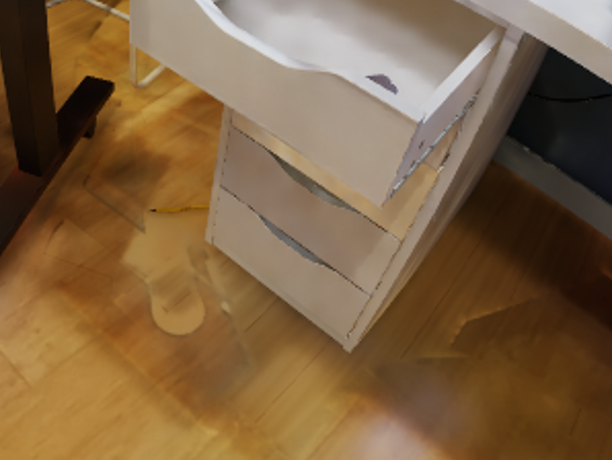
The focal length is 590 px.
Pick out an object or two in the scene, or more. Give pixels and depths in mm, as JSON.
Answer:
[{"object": "lowest desk drawer", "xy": [253, 239], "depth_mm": 1059}]

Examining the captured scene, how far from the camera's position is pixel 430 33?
2.319ft

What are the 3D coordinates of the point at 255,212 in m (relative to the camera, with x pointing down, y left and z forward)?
(-0.030, 0.086, 1.012)

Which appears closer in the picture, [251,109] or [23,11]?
[251,109]

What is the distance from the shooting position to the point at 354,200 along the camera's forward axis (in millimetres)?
849

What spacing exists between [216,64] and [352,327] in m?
0.619

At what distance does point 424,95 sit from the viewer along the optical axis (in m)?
0.619

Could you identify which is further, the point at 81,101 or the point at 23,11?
the point at 81,101

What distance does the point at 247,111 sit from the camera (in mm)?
549

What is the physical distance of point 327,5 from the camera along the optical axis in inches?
27.59

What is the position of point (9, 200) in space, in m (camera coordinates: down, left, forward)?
(-0.046, 0.531, 0.973)

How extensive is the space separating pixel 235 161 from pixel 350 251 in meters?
0.239

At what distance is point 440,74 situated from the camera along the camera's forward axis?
0.652 meters

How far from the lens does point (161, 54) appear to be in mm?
574

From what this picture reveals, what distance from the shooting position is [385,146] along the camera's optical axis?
1.561ft

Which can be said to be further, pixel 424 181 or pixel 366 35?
pixel 424 181

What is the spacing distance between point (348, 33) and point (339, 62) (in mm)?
64

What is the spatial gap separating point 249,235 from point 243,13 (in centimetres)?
48.4
